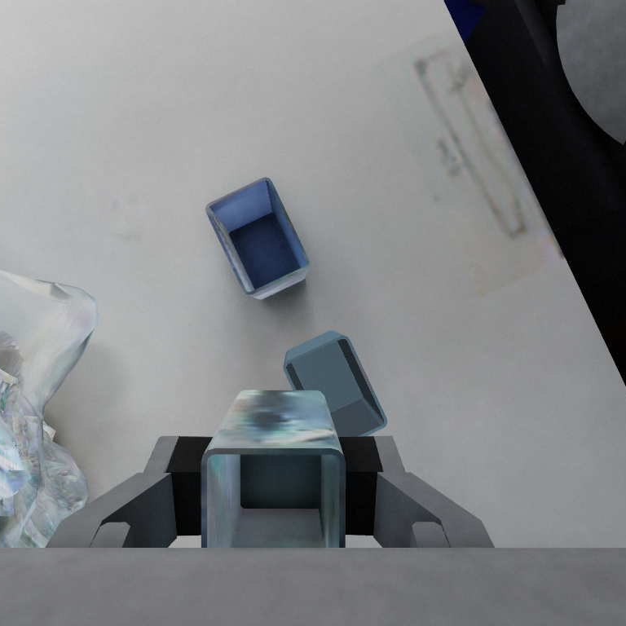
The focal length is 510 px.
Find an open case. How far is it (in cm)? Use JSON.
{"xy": [247, 216], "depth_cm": 26.0}
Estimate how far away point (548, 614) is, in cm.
7.0
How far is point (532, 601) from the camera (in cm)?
7.2
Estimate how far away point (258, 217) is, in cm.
27.4
